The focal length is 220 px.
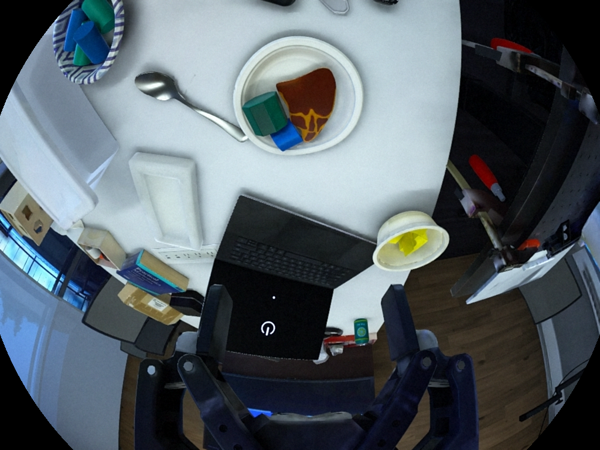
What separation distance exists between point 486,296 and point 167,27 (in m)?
0.718

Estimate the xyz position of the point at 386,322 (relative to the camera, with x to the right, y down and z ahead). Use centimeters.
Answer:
(4.7, 5.3, 10.5)

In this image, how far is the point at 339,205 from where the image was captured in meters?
0.374

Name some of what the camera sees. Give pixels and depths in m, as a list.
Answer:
- green prism block [264,109]: 0.208 m
- white bowl [436,235]: 0.382 m

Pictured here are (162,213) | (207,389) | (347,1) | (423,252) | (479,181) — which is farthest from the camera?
(479,181)

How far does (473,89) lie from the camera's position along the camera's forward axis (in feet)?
0.863

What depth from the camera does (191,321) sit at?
1.146 m

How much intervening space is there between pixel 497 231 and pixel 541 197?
7.7cm

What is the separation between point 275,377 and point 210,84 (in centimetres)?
173.1

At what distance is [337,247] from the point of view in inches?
17.64

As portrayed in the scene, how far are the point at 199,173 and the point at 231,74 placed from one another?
0.553 ft

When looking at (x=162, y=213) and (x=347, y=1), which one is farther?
(x=162, y=213)

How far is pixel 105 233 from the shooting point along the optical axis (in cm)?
44.2

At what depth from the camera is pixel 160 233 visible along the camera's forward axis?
1.335 ft

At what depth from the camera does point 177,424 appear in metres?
0.061

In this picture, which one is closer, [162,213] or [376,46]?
[376,46]

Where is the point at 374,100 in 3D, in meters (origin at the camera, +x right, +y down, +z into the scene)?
(0.091, -0.152, 0.229)

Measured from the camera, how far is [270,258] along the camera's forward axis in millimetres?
484
